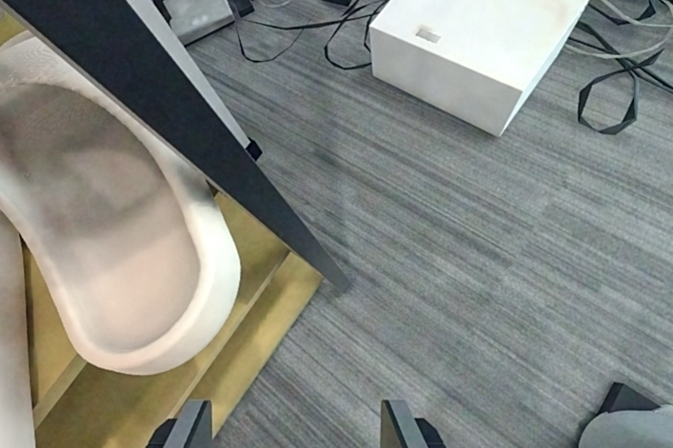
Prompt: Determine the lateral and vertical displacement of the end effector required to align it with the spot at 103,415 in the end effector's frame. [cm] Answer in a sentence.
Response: Go 19.9cm to the left and 16.8cm down.

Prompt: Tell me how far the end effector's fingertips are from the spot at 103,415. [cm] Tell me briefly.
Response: Approximately 36.8cm.

